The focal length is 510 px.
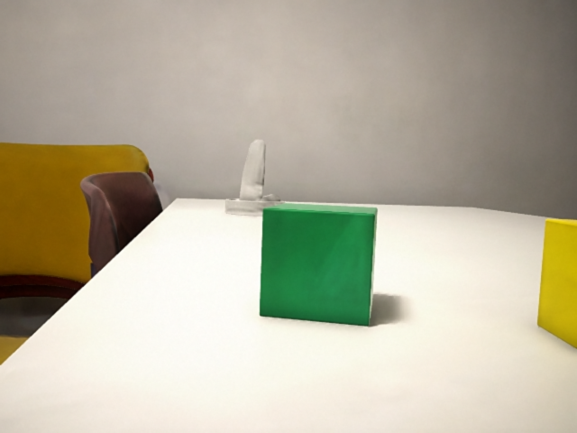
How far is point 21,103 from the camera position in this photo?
3.888ft

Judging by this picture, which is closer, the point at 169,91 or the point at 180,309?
the point at 180,309

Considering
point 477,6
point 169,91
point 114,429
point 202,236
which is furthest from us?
point 477,6

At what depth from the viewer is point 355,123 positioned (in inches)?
52.18

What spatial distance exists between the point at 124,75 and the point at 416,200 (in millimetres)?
813

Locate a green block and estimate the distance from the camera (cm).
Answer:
[337, 247], 21.9 cm

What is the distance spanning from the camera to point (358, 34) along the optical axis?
4.286ft

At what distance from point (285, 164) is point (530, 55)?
74.8cm

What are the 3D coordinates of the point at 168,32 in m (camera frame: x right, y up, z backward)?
(-0.292, 0.448, -1.227)

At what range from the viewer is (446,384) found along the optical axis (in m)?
0.16

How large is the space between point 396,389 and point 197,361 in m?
0.07

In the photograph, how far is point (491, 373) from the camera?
6.76 inches

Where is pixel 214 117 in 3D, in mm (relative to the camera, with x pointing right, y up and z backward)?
(-186, 247, -1263)

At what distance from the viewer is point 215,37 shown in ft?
4.09

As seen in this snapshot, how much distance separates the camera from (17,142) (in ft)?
3.91

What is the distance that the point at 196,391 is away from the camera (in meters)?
0.15

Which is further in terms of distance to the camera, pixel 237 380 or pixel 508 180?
pixel 508 180

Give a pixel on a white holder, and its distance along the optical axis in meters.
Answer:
(256, 161), 0.797 meters

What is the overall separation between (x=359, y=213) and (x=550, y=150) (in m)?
1.42
